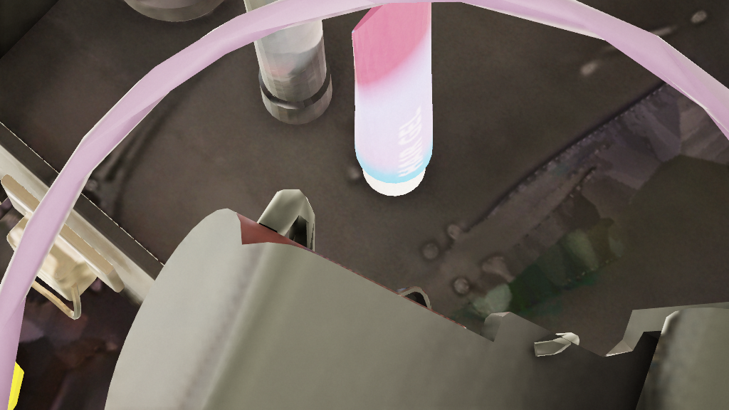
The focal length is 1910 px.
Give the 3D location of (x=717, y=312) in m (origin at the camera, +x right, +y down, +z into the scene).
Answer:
(0.065, 0.020, 0.354)

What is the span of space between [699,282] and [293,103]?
15.8 centimetres

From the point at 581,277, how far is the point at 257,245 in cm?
32.7

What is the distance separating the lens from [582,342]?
67.6 cm

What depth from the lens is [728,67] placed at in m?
0.705

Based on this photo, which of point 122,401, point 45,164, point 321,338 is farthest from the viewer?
point 45,164

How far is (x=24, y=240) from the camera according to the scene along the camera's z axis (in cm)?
40.1

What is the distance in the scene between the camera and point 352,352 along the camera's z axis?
364 millimetres

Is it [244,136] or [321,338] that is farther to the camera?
[244,136]

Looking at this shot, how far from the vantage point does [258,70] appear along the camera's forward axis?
708mm

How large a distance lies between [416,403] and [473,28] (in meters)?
0.359

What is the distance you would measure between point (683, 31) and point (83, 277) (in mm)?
239

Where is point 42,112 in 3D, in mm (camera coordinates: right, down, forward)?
(-119, -34, 704)

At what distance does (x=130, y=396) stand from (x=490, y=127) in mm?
323

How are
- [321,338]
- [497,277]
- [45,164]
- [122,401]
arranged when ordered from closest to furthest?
[321,338], [122,401], [45,164], [497,277]

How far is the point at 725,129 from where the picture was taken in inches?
14.47

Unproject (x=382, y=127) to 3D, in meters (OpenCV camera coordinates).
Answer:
(0.006, -0.025, 0.616)

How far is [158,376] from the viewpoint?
388mm

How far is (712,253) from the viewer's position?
68.4 centimetres

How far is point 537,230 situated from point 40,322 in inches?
8.05

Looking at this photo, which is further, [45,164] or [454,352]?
[45,164]

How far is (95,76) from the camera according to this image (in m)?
0.708
